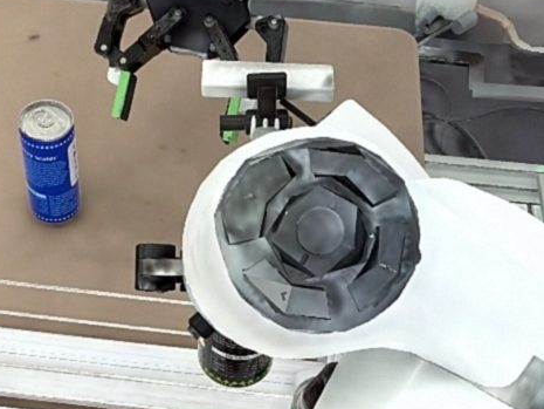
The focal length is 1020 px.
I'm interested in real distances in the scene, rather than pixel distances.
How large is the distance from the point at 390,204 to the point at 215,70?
236mm

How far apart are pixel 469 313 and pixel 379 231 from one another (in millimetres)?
49

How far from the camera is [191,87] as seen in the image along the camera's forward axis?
116.1cm

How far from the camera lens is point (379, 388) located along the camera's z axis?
15.30 inches

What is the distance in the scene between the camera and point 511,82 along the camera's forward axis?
2.516m

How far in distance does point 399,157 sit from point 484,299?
0.151 m

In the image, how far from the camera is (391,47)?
4.040 ft

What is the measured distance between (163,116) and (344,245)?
2.641 feet

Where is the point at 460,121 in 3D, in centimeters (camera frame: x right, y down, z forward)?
(43.6, -19.3, 238.9)

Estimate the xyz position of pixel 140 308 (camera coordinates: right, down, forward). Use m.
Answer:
(-0.126, 0.100, 0.973)

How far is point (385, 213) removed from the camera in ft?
1.142

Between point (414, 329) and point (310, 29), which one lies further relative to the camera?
point (310, 29)

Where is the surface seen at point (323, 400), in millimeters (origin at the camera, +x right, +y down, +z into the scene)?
(21, 79, 412)

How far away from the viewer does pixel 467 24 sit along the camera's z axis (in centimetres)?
240.7

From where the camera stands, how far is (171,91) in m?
1.153

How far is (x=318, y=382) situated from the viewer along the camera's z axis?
0.528m

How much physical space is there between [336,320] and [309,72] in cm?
25.2

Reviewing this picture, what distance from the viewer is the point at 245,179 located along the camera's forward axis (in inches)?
14.07

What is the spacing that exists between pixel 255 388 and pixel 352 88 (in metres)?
0.412
